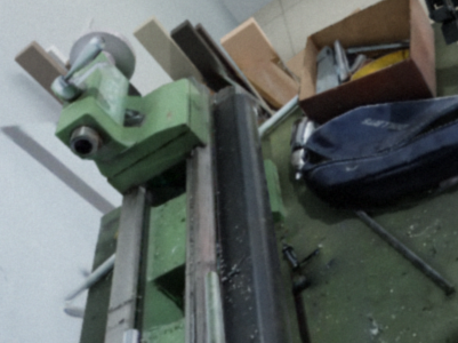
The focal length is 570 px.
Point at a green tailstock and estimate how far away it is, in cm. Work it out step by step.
Pixel: (174, 127)
Opposite edges: (59, 76), (190, 155)
Size in the image = sqrt((190 - 59)^2 + (155 - 76)^2) = 153 px
Real size ≈ 16.4 cm
Depth = focal length * real size / size in the image = 570 * 16.4 / 153 = 61.1 cm
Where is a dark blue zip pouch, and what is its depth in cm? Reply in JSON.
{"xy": [403, 151], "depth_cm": 60.9}
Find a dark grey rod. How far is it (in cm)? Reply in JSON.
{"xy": [398, 242], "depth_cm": 60.0}
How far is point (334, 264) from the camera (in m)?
0.646
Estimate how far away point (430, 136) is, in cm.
59.2
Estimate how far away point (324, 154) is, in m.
0.695
